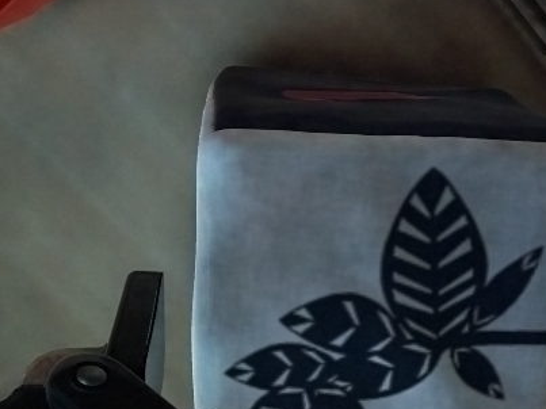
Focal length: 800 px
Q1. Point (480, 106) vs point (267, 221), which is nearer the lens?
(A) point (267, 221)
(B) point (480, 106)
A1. (A) point (267, 221)

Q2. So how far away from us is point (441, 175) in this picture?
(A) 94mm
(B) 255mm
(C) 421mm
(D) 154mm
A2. (D) 154mm

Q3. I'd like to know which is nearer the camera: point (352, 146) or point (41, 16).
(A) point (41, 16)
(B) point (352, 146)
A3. (B) point (352, 146)

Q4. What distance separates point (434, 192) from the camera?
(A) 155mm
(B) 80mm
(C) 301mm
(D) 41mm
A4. (A) 155mm

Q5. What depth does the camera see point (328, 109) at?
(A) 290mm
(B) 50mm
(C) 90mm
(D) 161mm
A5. (D) 161mm

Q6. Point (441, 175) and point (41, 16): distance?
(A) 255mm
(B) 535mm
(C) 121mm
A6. (C) 121mm

